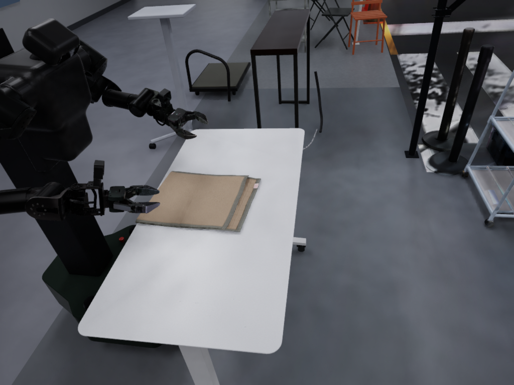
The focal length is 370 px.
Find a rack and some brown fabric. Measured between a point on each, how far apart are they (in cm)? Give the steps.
Rack: pixel (503, 199), depth ≈ 220.0 cm
Brown fabric: pixel (216, 194), depth ≈ 151.4 cm
Gap across the image ≈ 161.9 cm
Depth gap = 220.0 - 151.4 = 68.6 cm
Distance = sqrt(gap across the image^2 + depth gap^2) = sqrt(161.9^2 + 68.6^2) = 175.8 cm
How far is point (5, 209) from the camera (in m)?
1.129
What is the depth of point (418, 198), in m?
2.603
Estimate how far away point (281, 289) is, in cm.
112.7
